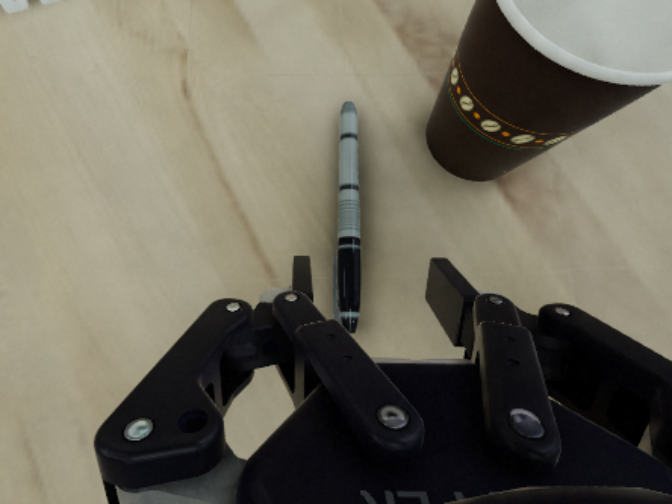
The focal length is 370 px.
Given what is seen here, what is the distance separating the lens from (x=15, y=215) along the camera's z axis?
0.19 m

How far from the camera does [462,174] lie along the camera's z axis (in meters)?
0.22

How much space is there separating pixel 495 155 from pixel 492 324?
116 millimetres

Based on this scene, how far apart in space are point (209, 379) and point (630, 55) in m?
0.22

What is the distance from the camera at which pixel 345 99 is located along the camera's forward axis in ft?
0.76

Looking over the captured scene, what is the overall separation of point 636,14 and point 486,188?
9.7 centimetres

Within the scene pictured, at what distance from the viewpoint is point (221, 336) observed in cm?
10.0

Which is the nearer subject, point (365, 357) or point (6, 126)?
point (365, 357)

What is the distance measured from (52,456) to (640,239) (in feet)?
1.11

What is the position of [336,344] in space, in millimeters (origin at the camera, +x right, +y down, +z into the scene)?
(0, 23, 92)

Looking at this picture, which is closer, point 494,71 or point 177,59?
point 494,71

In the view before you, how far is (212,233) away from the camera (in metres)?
0.20

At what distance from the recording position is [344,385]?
3.12 inches

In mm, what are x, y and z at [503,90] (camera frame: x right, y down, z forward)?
(65, -64, 150)

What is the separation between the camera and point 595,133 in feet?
0.81

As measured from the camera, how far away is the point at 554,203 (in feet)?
0.76

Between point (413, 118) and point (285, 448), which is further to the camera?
point (413, 118)
